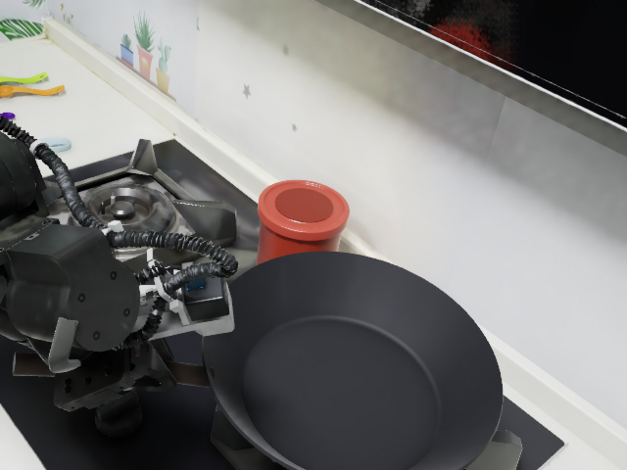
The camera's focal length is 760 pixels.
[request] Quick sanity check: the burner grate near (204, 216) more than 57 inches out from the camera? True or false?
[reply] False
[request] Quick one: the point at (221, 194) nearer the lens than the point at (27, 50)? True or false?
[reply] True
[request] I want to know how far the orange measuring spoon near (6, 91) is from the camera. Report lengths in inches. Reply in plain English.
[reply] As far as I can tell, the orange measuring spoon near (6, 91) is 50.4 inches from the camera.
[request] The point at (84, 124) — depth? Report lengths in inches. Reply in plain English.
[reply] The distance between the camera and the point at (84, 124) comes out to 48.6 inches.
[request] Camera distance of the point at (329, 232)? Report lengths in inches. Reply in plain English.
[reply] From the lens, the point at (329, 232) is about 34.1 inches away.
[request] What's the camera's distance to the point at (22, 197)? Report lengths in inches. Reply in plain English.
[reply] From the lens, the point at (22, 197) is about 19.2 inches away.
